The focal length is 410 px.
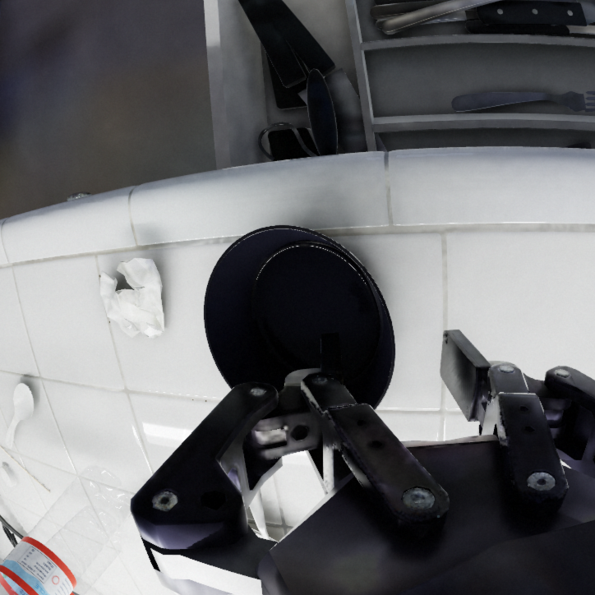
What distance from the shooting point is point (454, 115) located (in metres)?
0.317

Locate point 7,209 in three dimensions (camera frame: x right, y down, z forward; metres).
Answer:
(-1.330, -0.399, 1.546)

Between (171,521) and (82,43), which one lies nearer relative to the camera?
(171,521)

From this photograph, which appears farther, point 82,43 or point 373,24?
point 82,43

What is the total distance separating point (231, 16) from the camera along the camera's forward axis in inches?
12.35

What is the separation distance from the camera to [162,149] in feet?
4.065

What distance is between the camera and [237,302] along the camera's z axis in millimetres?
208

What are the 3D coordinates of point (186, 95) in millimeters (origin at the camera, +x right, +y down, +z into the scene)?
(-353, -632, 1165)

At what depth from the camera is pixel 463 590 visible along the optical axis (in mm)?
33

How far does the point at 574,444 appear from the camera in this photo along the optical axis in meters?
0.107

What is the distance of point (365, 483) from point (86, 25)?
175.0 centimetres

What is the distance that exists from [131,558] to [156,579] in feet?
0.124

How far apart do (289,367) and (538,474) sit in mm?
164

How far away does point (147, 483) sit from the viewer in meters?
0.077

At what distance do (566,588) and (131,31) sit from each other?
159.6 cm

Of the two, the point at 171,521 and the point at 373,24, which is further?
the point at 373,24

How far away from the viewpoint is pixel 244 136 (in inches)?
13.78

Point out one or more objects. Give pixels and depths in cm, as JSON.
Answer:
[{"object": "white spoon", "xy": [22, 392], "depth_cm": 33.8}]
